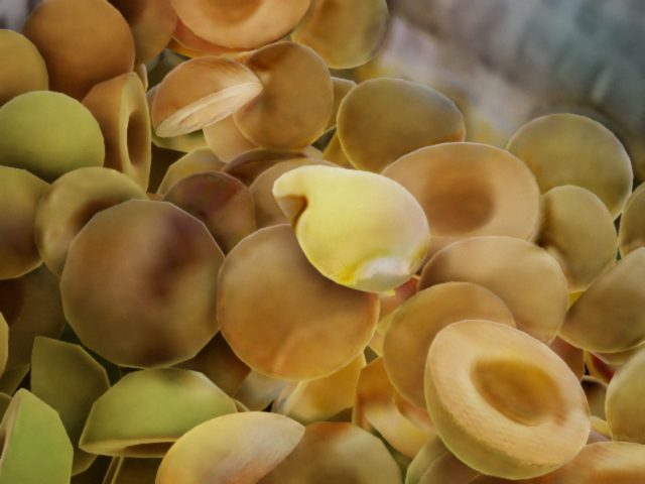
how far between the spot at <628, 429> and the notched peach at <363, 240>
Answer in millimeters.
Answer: As the crow flies, the spot at <628, 429> to the notched peach at <363, 240> is 108 mm.
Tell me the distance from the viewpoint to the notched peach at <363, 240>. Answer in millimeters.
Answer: The distance from the camera to the notched peach at <363, 240> is 428 mm.
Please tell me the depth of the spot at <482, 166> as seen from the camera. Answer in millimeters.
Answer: The camera sees the spot at <482, 166> at a depth of 492 mm.
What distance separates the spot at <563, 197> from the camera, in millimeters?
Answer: From the lens, the spot at <563, 197> is about 473 mm away.
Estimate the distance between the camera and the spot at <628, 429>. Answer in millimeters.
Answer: Looking through the camera, the spot at <628, 429> is about 430 mm away.
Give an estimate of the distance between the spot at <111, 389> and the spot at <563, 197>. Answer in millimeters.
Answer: The real-world distance between the spot at <111, 389> and the spot at <563, 197> is approximately 177 mm.
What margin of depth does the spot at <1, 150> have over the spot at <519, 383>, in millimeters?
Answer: The camera's distance to the spot at <1, 150> is greater than its distance to the spot at <519, 383> by 83 mm.
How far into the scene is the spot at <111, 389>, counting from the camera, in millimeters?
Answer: The estimated depth of the spot at <111, 389> from the camera is 450 mm.
